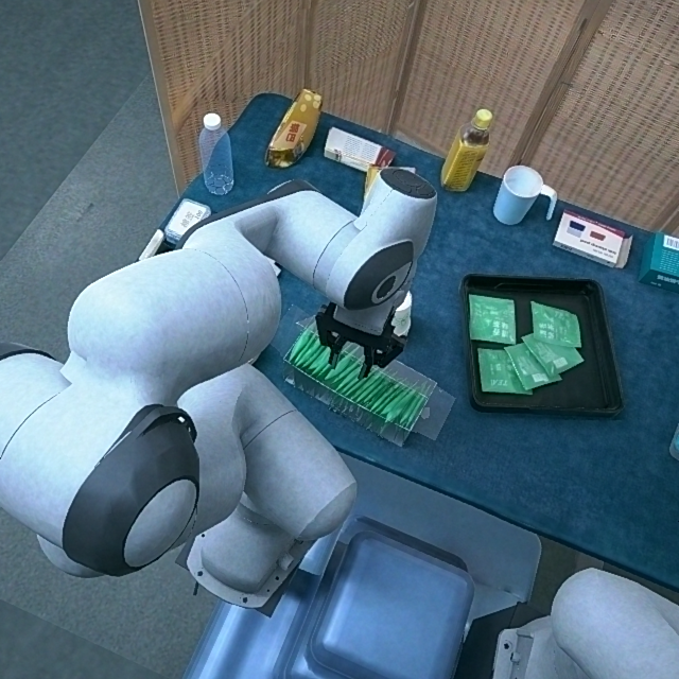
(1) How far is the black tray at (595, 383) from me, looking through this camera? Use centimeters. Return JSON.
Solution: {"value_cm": 125.2}
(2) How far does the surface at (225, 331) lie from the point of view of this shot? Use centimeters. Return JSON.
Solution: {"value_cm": 52.1}
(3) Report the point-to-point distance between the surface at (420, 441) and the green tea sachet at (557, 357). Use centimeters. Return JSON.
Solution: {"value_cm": 31.1}
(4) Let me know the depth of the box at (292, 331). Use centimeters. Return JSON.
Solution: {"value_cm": 114.5}
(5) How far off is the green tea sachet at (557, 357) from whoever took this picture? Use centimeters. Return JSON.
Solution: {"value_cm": 125.7}
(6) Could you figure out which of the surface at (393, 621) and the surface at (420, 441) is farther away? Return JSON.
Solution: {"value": "surface at (420, 441)"}
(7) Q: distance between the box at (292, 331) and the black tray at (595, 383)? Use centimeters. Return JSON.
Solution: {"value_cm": 57.0}
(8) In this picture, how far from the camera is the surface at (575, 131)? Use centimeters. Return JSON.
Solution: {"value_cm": 194.2}
